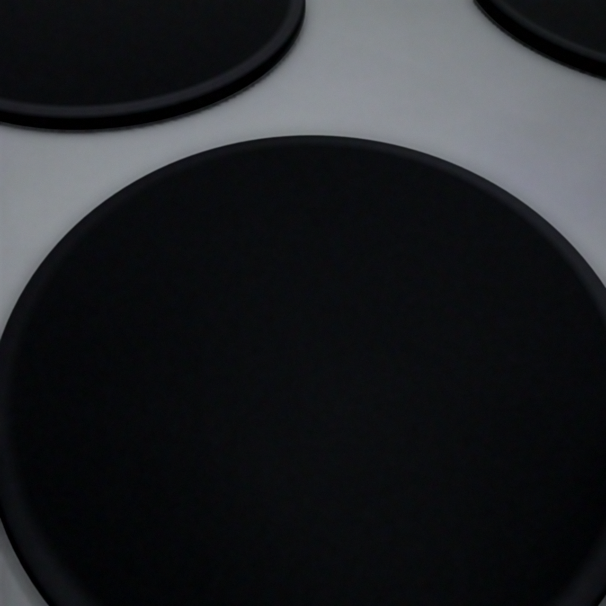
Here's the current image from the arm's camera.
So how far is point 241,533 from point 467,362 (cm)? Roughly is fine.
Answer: around 5 cm
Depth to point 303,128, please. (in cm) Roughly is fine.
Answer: around 15 cm
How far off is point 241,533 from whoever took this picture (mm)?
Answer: around 89 mm
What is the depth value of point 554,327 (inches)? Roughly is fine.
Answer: around 4 in
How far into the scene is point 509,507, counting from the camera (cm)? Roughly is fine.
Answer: around 9 cm
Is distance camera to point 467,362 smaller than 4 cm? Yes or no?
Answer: no
